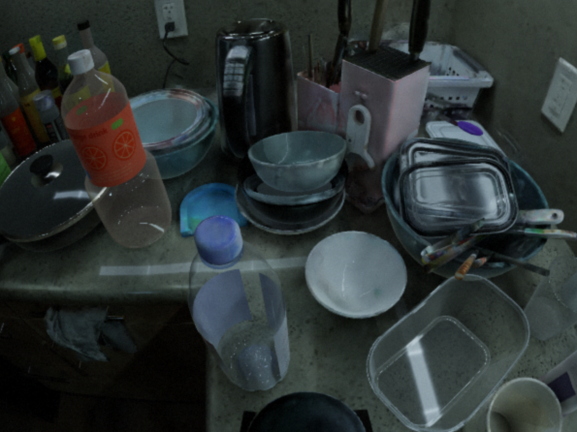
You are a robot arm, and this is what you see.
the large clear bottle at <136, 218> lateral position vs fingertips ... Left by 9.4 inches
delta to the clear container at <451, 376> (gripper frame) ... Right by 7.2 inches, down by 5.5 inches and forward by 9.3 inches
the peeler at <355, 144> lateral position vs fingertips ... Right by 3.1 inches
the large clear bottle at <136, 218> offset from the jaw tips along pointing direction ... 13.5 inches
